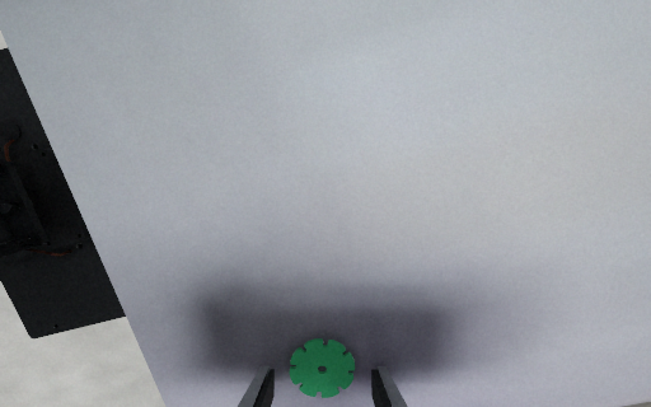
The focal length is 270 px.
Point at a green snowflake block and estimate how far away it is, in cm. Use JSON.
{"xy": [341, 363], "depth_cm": 13.7}
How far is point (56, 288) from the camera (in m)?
0.523
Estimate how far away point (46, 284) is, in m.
0.522
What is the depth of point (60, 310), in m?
0.532
